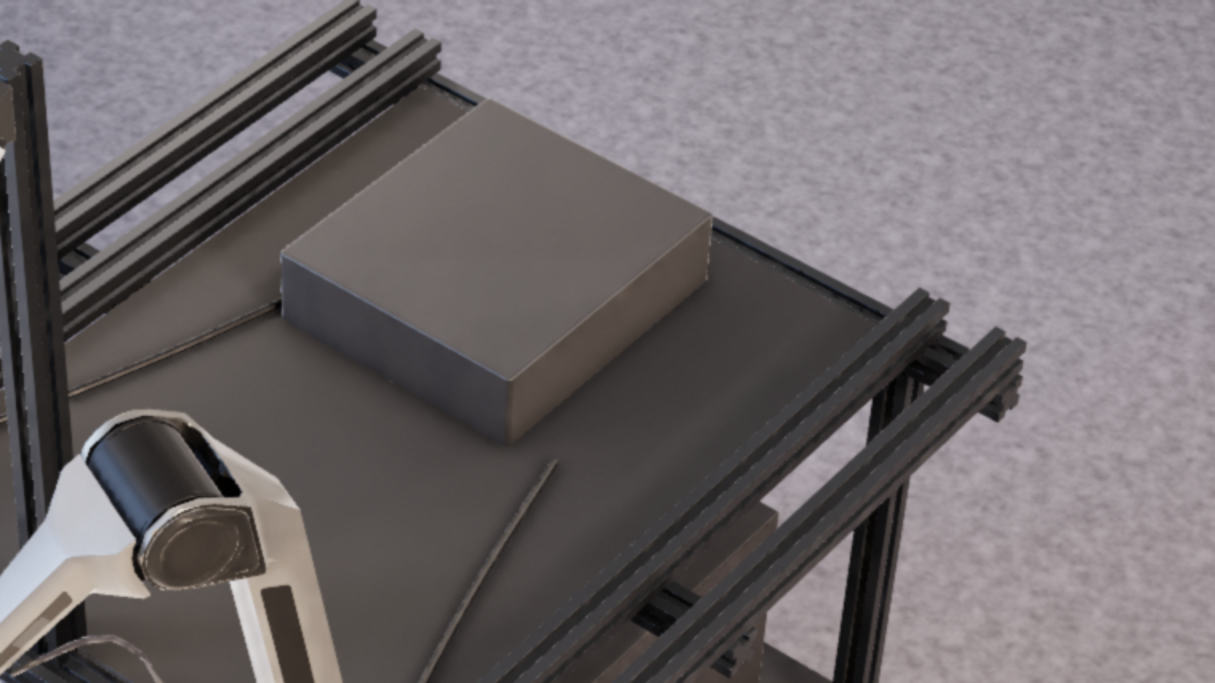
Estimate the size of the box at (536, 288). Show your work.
Physical size ≈ 24.6 cm
Edges: (363, 190), (632, 342)
Apparent size = √((632 - 363)² + (342 - 190)²) = 309 px
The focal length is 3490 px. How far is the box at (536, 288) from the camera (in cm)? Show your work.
Depth = focal length × physical size / apparent size = 3490 × 24.6 / 309 = 277.8 cm
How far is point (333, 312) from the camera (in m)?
2.702
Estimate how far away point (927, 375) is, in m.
2.776
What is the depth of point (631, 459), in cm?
265.5
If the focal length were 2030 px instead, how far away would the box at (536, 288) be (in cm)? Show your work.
Depth = focal length × physical size / apparent size = 2030 × 24.6 / 309 = 161.6 cm
